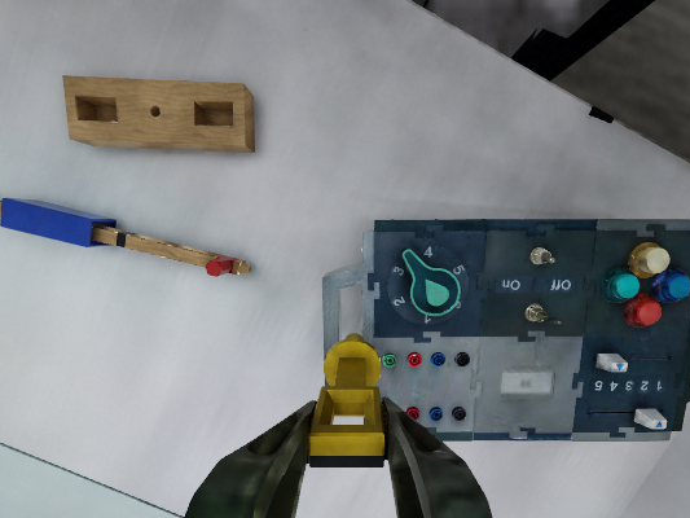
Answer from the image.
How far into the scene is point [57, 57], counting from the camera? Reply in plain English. 0.311 metres from the camera.
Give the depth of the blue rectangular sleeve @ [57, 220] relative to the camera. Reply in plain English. The blue rectangular sleeve @ [57, 220] sits about 0.300 metres away.
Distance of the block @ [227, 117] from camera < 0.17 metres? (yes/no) no
